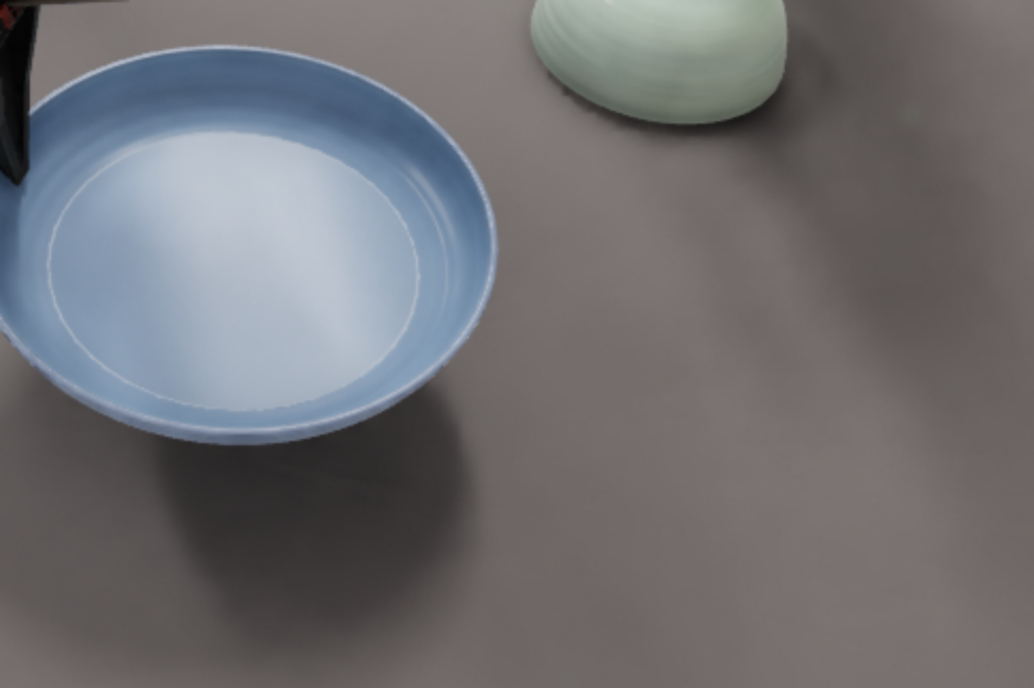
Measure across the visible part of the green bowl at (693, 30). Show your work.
Physical size ≈ 12.9 cm
Edges: (531, 18), (786, 18)
Size in pixels = 786 - 531 = 255 px
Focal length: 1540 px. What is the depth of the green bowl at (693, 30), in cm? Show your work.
Distance = focal length × physical size / size in pixels = 1540 × 12.9 / 255 = 77.9 cm
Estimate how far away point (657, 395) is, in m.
0.655
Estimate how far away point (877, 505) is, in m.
0.627
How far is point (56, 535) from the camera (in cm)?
58.3
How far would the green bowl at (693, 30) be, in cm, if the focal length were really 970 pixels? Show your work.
Distance = focal length × physical size / size in pixels = 970 × 12.9 / 255 = 49.1 cm
